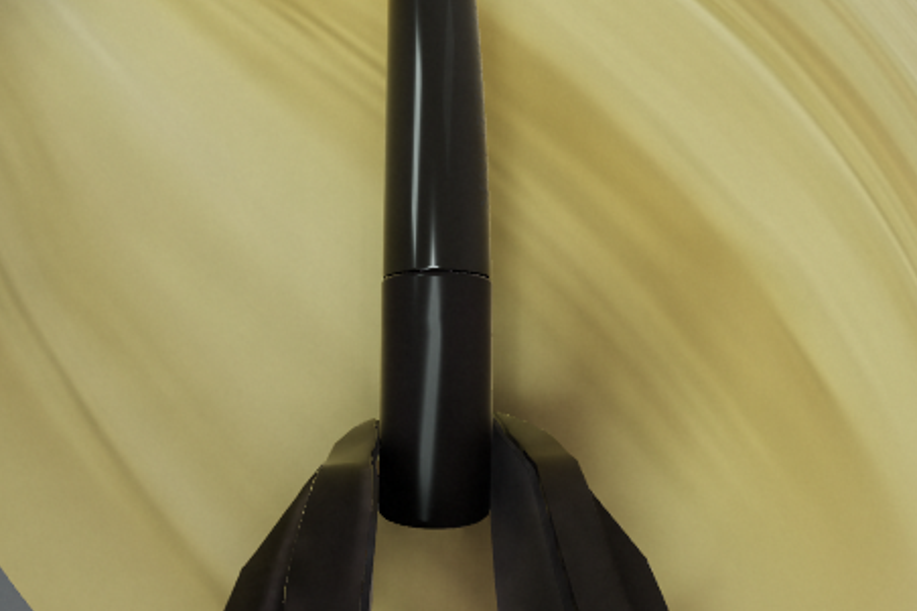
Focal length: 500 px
What left/right and up/down correction puts the black marker pen near (435, 35) dead ahead of the jaws (millimetres)? right by 0 millimetres, up by 66 millimetres
How far to go forward till I'm level with the black marker pen near (435, 35) (millimetres)? 19 millimetres
